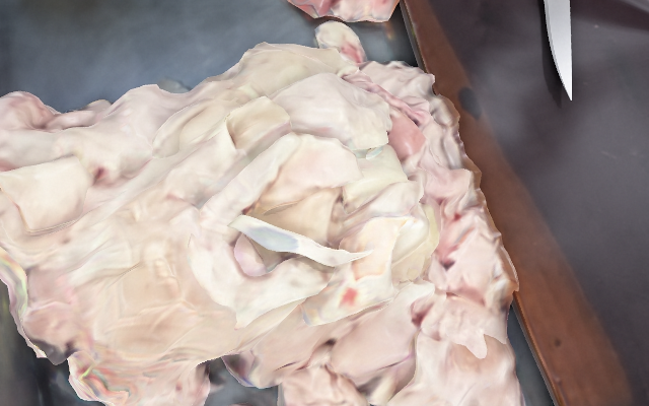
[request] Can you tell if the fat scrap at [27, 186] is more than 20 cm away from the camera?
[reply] Yes.
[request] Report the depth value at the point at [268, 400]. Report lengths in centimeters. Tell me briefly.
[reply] Depth: 40.6 cm.
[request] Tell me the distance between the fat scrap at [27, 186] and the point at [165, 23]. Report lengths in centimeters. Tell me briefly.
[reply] Approximately 19.5 cm.
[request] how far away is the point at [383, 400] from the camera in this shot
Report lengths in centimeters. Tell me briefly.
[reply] The point at [383, 400] sits about 39.0 cm away.
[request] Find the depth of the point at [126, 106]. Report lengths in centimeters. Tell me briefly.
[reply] Roughly 36.1 cm from the viewpoint.
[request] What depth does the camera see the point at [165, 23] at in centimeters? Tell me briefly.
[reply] It's roughly 47.4 cm from the lens.
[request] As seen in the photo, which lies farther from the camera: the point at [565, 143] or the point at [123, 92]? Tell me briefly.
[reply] It's the point at [123, 92].
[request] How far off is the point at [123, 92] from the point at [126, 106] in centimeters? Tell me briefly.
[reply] The distance is about 11.5 cm.
